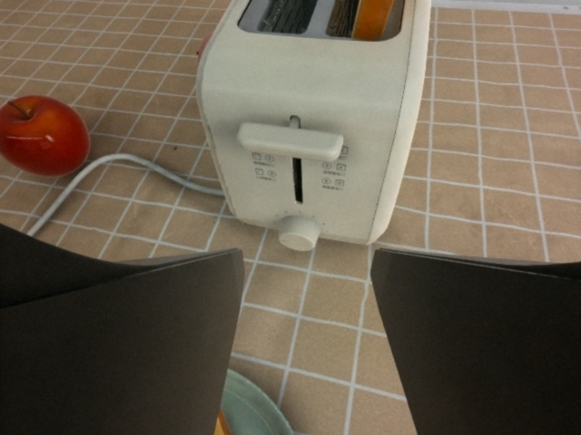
The camera's distance to the red apple located at <57, 145> comes out to 32.3 cm.
Ranking the white power cord located at <163, 172> and point <93, 114> by depth, the farther comes out as point <93, 114>.
Relative to the camera, point <95, 70> is deeper than point <262, 25> by 24.0 cm.
The distance from the camera to point <110, 98> is 42.8 cm.
For point <148, 316> versus point <461, 46>, the deeper object is point <461, 46>.
Along the camera's viewing axis, point <192, 144> is 37.6 cm out.
